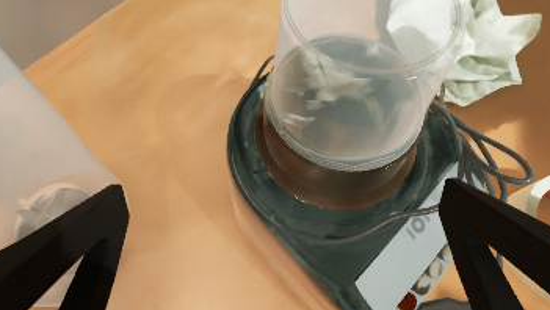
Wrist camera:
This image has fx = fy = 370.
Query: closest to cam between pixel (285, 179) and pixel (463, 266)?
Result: Between pixel (285, 179) and pixel (463, 266), the one more in the foreground is pixel (463, 266).
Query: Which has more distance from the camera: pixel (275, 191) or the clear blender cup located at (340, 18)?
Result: Of the clear blender cup located at (340, 18) and pixel (275, 191), the one farther from the camera is pixel (275, 191).
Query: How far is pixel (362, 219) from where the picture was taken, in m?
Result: Pixel (362, 219) lies at roughly 0.229 meters from the camera.
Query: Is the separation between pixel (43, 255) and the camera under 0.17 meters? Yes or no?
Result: Yes.
